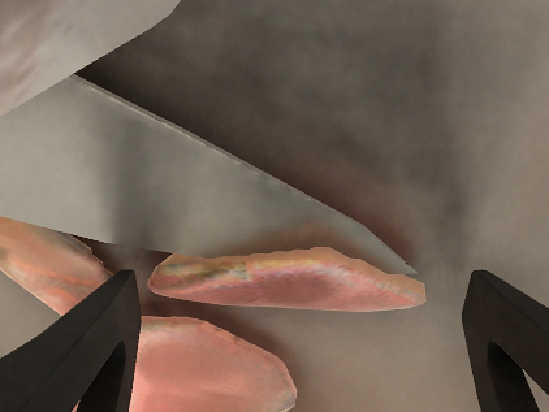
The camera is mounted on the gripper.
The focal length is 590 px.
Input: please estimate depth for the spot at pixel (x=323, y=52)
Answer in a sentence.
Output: It's about 97 mm away.
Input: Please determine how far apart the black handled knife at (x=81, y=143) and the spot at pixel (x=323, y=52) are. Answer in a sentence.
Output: I'd say 42 mm.
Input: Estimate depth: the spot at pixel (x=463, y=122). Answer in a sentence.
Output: It's 107 mm away.
